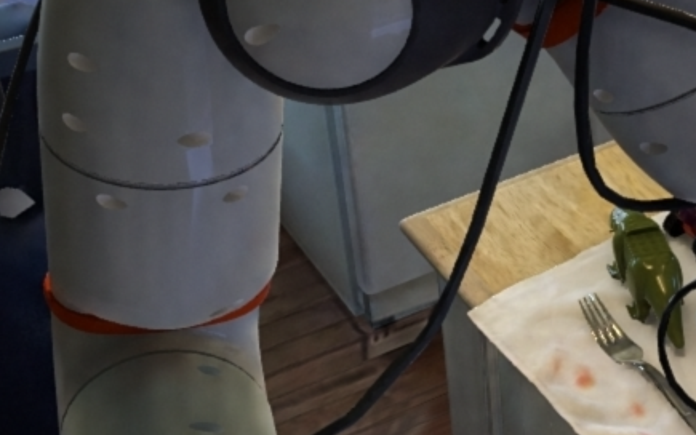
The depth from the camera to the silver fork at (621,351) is 1.40 m.
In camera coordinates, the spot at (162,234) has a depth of 0.75 m.
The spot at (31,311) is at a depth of 1.83 m.
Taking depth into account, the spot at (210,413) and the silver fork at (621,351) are 0.64 m apart.
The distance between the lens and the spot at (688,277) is 1.47 m.
